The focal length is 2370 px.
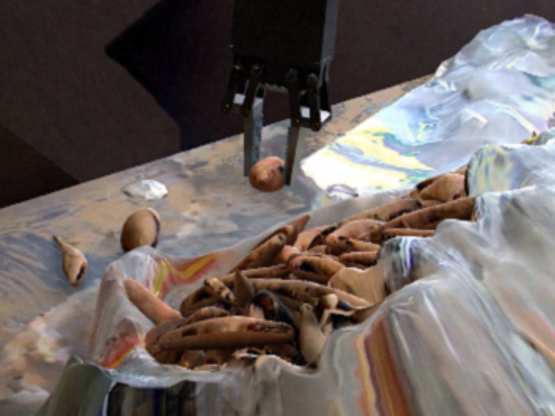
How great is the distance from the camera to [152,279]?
229.0 centimetres

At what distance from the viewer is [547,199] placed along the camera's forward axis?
2.081m

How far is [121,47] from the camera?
3992 millimetres

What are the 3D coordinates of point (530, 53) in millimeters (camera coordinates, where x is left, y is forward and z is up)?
(-295, 2773, 180)

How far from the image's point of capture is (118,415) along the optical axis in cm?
201.2

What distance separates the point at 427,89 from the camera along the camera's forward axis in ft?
8.971

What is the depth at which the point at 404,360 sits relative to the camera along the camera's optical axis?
1.912m

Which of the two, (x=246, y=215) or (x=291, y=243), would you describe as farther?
(x=246, y=215)

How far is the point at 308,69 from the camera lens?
2.271m

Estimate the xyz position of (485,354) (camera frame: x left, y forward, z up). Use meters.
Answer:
(-0.170, 1.938, -0.119)

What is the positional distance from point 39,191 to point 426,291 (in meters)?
2.342

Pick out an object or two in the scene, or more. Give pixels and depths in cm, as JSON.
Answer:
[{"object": "sweet potato", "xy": [263, 175], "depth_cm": 227.5}]

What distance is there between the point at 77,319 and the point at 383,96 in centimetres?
60.6

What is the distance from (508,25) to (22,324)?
2.631 feet

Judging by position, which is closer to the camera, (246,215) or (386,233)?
(386,233)

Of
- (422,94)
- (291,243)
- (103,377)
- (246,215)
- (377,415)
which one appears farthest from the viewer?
(422,94)

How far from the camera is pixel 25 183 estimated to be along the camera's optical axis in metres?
4.242

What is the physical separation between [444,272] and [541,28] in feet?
2.915
